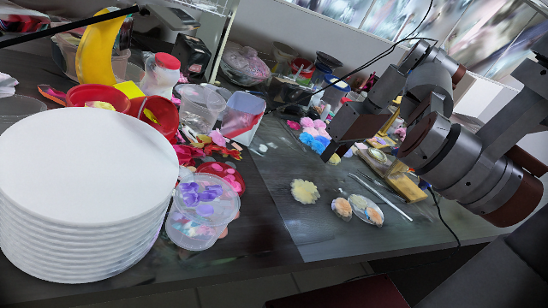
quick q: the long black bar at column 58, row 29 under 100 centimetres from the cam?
yes

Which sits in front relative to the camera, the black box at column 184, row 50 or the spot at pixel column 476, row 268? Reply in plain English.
Weighing the black box at column 184, row 50 against the spot at pixel column 476, row 268 for camera distance, the nearer is the spot at pixel column 476, row 268.

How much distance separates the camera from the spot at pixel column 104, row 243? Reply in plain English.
Looking through the camera, the spot at pixel column 104, row 243 is about 36.5 centimetres away.

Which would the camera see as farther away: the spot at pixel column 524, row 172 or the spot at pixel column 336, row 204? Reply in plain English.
Between the spot at pixel column 336, row 204 and the spot at pixel column 524, row 172, the one that lies farther from the camera is the spot at pixel column 336, row 204.

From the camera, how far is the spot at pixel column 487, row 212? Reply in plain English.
Looking through the camera, the spot at pixel column 487, row 212 is about 37.8 centimetres away.

